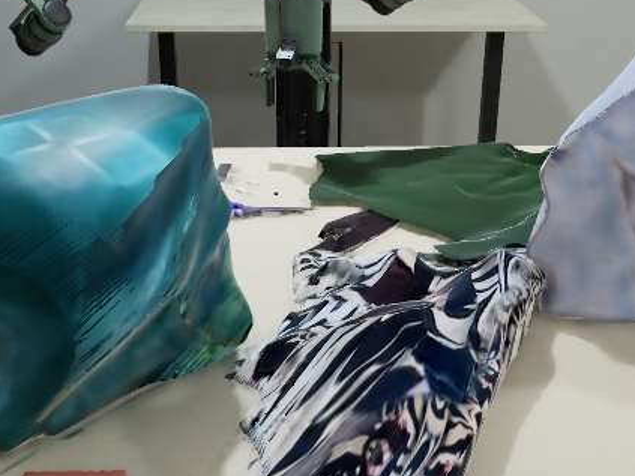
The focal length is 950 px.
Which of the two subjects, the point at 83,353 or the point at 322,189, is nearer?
the point at 83,353

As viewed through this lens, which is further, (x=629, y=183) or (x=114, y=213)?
(x=629, y=183)

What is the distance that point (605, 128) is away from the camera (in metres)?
1.08

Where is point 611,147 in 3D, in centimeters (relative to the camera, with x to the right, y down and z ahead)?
(34.0, -10.4, 109.7)

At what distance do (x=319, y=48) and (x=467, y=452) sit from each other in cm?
90.5

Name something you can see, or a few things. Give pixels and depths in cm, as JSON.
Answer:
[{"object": "dark brown strip", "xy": [364, 221], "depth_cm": 144.9}, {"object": "dark green cloth", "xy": [484, 189], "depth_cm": 156.3}, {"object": "white bag", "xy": [602, 260], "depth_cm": 114.8}]

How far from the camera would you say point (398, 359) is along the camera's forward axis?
3.148ft

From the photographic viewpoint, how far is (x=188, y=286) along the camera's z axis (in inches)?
40.18

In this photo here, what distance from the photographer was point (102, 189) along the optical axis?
0.91 m

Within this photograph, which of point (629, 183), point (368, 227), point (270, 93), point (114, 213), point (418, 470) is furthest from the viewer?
point (270, 93)

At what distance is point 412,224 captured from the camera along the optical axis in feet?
4.70

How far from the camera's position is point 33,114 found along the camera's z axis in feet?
3.36

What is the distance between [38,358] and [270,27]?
876 millimetres

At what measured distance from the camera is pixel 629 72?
3.488ft

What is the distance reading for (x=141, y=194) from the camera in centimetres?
92.8

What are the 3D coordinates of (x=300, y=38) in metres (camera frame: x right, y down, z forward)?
(-0.028, -0.334, 1.595)

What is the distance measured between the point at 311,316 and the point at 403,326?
0.17 m

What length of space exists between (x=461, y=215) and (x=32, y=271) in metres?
0.78
